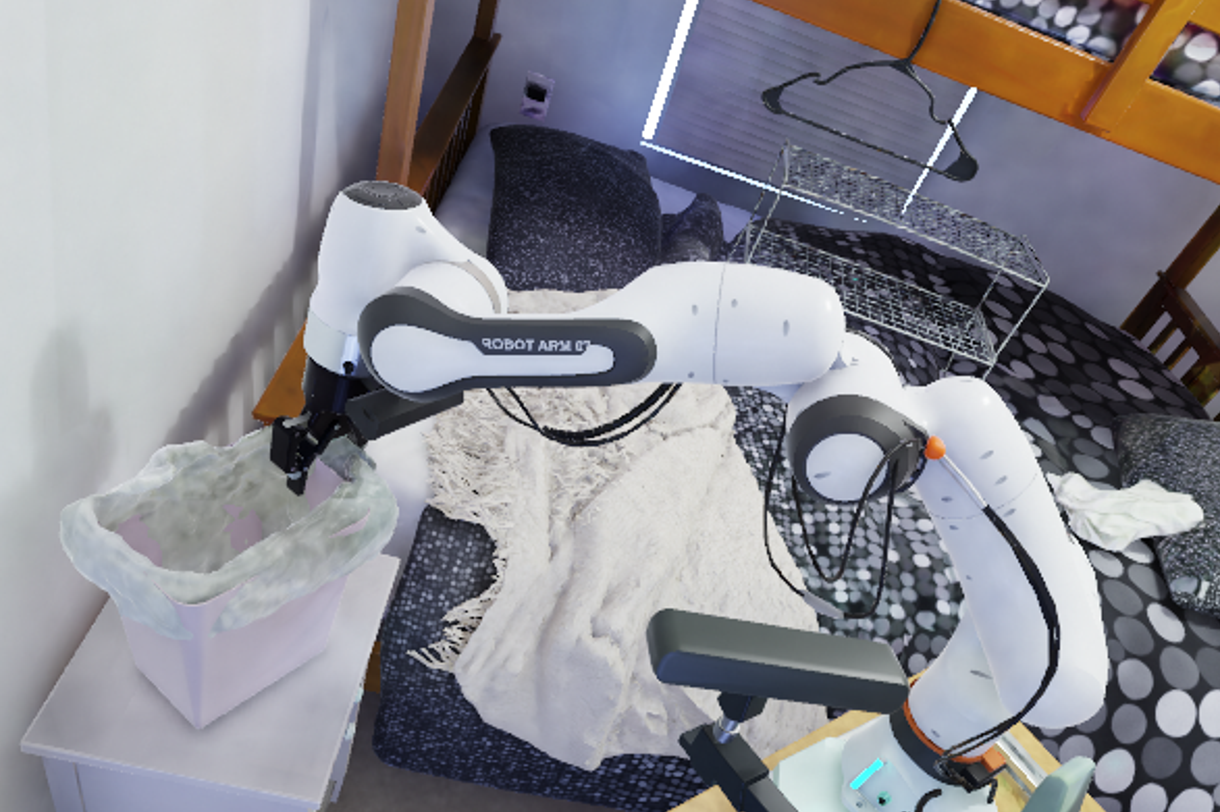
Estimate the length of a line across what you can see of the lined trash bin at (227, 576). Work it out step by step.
True span ~ 31.5 cm
Edge pixels: (122, 624), (375, 465)
Apparent span = sqrt((375 - 122)**2 + (624 - 465)**2) = 299 px
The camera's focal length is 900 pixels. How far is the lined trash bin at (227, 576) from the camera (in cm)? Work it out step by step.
Depth = focal length * true span / apparent span = 900 * 31.5 / 299 = 94.8 cm
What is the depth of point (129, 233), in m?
0.97
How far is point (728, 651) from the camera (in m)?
0.55
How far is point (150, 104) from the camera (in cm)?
93.6
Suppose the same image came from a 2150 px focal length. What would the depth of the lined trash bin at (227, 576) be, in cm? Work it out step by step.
Depth = focal length * true span / apparent span = 2150 * 31.5 / 299 = 226.5 cm
